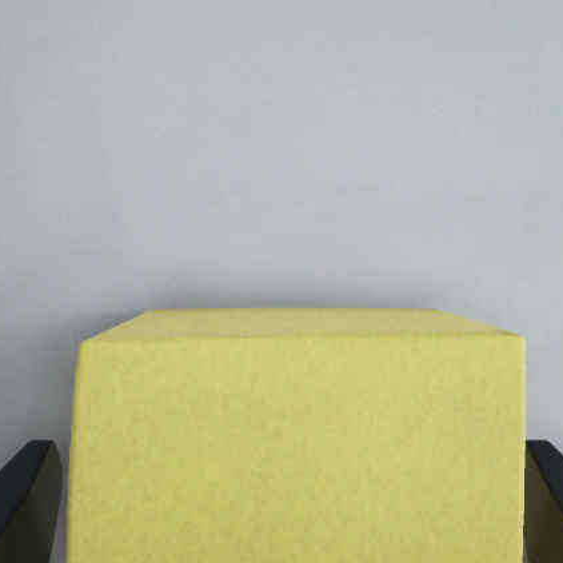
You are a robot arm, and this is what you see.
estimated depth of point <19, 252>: 15.5 centimeters
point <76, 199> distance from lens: 15.4 centimeters
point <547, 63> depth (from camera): 15.3 centimeters
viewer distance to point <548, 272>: 15.5 centimeters
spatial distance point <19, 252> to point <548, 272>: 10.9 centimeters
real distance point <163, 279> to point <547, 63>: 8.9 centimeters
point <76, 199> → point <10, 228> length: 1.5 centimeters
